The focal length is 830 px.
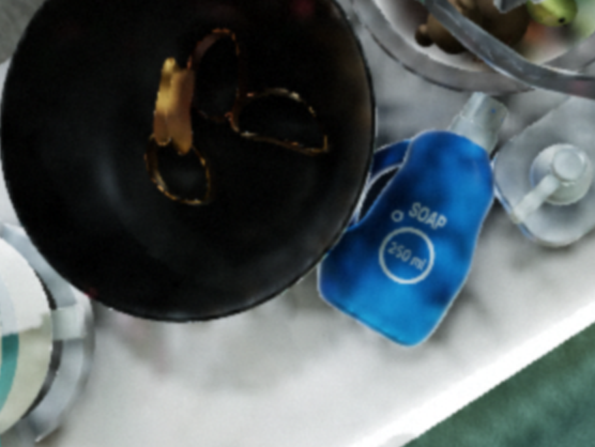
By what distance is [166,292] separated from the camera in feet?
1.30

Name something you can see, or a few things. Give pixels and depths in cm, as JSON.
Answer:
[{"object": "blue bottle", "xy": [417, 209], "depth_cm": 39.3}]

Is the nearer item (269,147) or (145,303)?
(145,303)

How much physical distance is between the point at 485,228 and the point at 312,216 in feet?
0.30

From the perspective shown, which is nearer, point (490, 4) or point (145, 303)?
point (145, 303)

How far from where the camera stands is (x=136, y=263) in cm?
41.1

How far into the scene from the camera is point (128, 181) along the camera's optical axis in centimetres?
43.3

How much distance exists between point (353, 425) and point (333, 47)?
19.3 centimetres

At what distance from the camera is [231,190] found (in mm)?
421

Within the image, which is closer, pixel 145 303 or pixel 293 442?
pixel 145 303

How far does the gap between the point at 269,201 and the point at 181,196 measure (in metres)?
0.05

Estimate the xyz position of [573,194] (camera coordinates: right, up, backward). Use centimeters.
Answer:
(12.7, 1.3, -37.7)

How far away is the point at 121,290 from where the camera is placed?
387 millimetres

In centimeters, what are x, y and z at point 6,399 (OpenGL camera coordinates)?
(-13.8, -8.4, -40.2)

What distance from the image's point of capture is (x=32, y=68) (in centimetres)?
39.5

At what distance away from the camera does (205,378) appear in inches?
17.84

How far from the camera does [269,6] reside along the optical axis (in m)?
0.41

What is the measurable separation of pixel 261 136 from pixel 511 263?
0.14m
